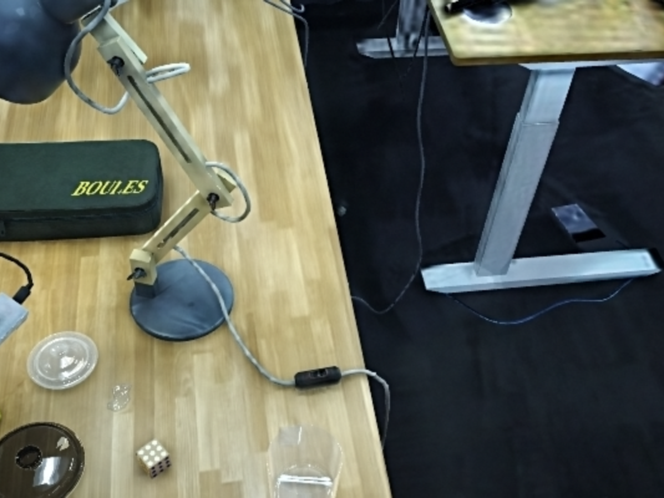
### What's the spatial distance between the dark green case at (105, 174) and the black inline switch at (328, 377)? (Unit: inches) No need to be exact.
19 inches

### Using depth, how far is the transparent pot lid at (9, 461) from the spot at (474, 350)? (Unit: inches) No need to be exact.
51 inches

### What's the straight distance from the small puzzle cube at (156, 455) over to the clear cup at (299, 460)? (Unit: inches) No need to be exact.
7 inches

### If I'm looking through this camera, how far away is the spot at (498, 377)? (Unit: inches) No need to be exact.
78 inches

### How far apart are the desk lamp at (5, 61) and the clear round plastic lid at (64, 364) in real space, point to point? (Unit: inches) No need to be exact.
17 inches

### The black inline switch at (328, 377) and the dark green case at (105, 174): which is further from the camera?
the dark green case

### how far is the spot at (82, 125) from the spot at (305, 394) in real life
(Unit: inches) No need to be exact.
27 inches

### Is the spot at (305, 394) out past 100 inches from the camera? Reply YES or NO.
NO

